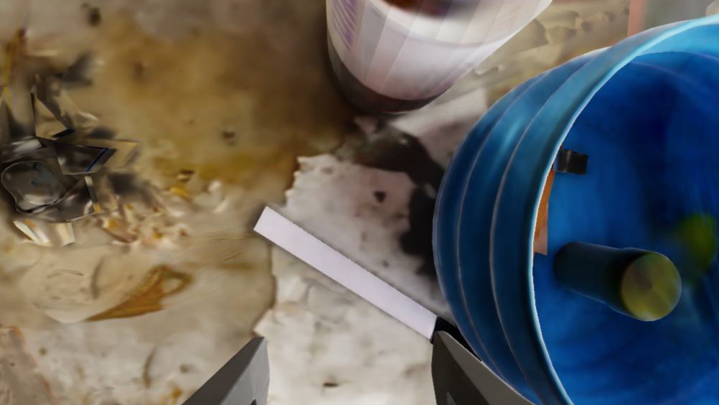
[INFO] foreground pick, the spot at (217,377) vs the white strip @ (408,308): the spot at (217,377)
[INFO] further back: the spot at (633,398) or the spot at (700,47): the spot at (633,398)
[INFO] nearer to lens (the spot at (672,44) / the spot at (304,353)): the spot at (672,44)
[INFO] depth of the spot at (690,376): 232 millimetres
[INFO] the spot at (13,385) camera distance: 253 millimetres
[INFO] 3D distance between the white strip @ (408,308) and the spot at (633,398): 144 millimetres
